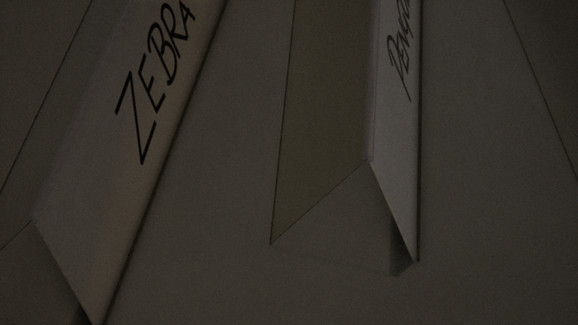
Input: Find the depth of the surface at (x=122, y=55).
A) 2520 mm
B) 1156 mm
C) 530 mm
Output: C
Input: What depth would a depth sensor at the camera report for the surface at (x=91, y=237)?
A) 159 mm
B) 495 mm
C) 280 mm
Output: B
Input: Compute the norm of the vector from the surface at (x=252, y=232) to the surface at (x=487, y=176).
A) 46 mm
B) 81 mm
Output: B
Input: What's the z-distance of the surface at (x=528, y=202) from the camera?
A) 548 mm
B) 380 mm
Output: A
Input: Let me know the depth of the surface at (x=79, y=322).
A) 1640 mm
B) 494 mm
C) 900 mm
D) 2988 mm
Output: B
